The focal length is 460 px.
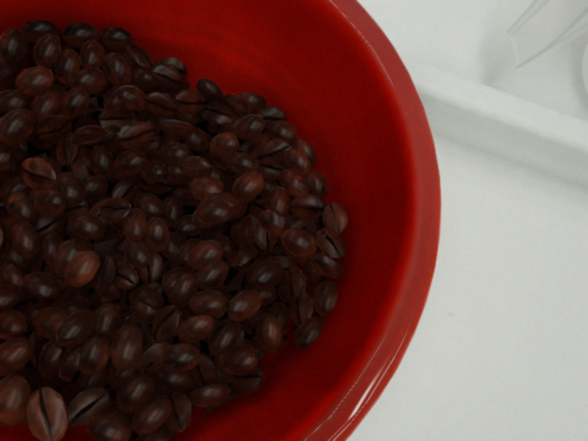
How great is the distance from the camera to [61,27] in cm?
14.5

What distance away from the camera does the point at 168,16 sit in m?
0.150

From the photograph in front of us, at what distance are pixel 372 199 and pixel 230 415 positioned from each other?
68mm

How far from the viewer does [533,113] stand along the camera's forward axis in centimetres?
16.3

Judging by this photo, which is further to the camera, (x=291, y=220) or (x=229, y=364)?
(x=291, y=220)

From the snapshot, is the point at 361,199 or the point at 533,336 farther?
the point at 533,336

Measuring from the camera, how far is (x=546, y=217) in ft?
0.592

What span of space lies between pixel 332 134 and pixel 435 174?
0.041 m

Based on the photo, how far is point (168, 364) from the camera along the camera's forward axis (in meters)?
0.116

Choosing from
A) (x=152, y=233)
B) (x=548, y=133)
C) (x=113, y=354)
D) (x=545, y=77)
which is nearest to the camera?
(x=113, y=354)

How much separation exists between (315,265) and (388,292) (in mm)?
26

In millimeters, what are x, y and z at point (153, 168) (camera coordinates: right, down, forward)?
(-42, -16, 139)

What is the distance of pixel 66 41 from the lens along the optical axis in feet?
0.475

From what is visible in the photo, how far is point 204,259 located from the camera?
129 mm

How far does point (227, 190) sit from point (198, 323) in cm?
4.8

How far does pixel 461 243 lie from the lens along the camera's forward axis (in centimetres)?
17.3

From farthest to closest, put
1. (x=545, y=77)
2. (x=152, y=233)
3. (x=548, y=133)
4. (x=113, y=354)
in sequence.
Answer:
(x=545, y=77), (x=548, y=133), (x=152, y=233), (x=113, y=354)

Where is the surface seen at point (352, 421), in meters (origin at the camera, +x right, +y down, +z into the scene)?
(0.012, 0.041, 0.094)

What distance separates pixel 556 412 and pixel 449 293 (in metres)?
0.053

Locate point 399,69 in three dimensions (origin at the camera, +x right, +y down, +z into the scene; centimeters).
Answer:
(2.8, -4.0, 12.2)

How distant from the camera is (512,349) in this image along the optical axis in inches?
6.44

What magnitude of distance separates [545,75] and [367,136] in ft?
0.406

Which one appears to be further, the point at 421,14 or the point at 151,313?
the point at 421,14
